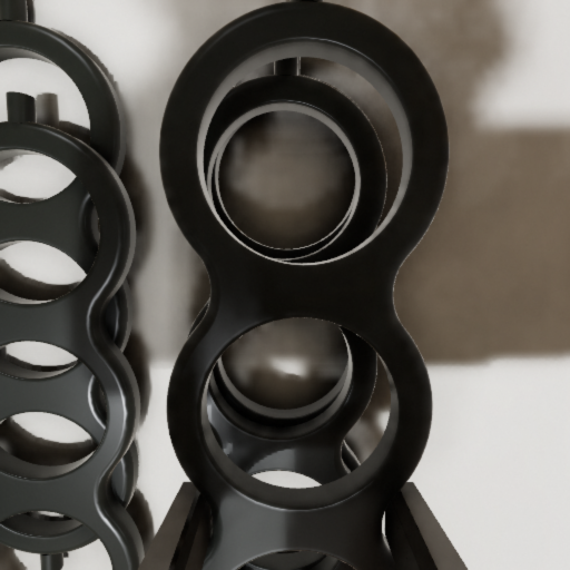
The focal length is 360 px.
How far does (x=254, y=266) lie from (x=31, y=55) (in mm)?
100

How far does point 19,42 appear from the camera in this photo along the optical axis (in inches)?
4.09

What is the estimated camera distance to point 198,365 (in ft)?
0.257

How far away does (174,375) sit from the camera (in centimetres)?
7.9

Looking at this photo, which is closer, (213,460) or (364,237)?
(213,460)

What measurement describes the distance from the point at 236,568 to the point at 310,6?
0.401 ft

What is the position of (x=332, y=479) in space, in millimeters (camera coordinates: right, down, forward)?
(15, 62, 115)

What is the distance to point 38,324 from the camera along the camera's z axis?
0.107 meters

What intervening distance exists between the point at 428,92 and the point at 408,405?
6.5 cm

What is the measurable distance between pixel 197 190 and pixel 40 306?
0.068 metres

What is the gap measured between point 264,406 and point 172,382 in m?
0.053

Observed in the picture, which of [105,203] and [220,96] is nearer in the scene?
[220,96]

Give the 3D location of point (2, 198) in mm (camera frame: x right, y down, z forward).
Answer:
(-89, -27, 113)

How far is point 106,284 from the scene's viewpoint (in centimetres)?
10.6

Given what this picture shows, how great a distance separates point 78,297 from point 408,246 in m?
0.093

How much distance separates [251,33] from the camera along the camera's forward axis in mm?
70

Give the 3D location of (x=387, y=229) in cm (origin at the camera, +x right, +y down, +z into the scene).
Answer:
(2.1, -1.1, 7.5)

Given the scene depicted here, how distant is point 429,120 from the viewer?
7.3 cm

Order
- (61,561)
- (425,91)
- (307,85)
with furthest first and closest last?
1. (61,561)
2. (307,85)
3. (425,91)

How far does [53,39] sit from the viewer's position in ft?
0.341

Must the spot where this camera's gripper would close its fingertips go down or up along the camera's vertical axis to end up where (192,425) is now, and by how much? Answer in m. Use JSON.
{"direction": "up", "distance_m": 0.024}

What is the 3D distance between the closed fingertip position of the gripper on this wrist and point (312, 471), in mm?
27

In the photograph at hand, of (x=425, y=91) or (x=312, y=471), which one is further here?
(x=312, y=471)

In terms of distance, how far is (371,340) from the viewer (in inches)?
3.07

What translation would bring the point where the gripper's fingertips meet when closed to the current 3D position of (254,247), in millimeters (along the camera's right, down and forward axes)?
(-13, -67, 23)

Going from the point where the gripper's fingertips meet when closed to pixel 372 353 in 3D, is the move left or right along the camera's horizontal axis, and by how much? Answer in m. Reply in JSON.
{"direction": "right", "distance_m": 0.023}

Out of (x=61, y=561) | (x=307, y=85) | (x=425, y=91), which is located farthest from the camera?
(x=61, y=561)
